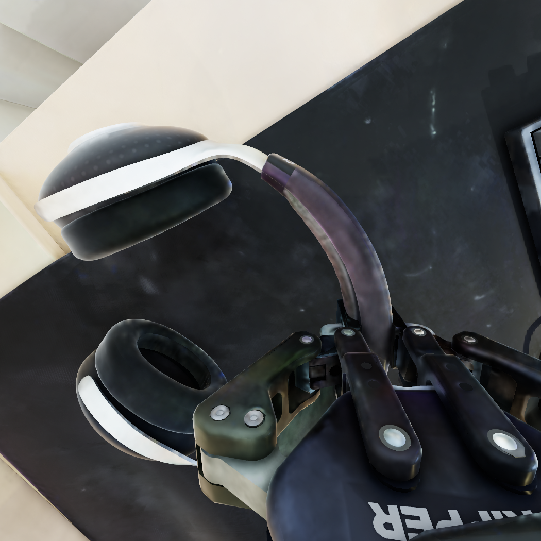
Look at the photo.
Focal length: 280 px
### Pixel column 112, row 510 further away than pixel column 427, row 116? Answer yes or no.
yes

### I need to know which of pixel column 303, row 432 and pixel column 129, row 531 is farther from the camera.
pixel column 129, row 531

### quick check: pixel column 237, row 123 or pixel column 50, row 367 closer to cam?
pixel column 237, row 123

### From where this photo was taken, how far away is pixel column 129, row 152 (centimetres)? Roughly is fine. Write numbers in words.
thirteen centimetres

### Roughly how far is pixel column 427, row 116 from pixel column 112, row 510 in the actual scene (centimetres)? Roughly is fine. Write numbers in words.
fifty-four centimetres

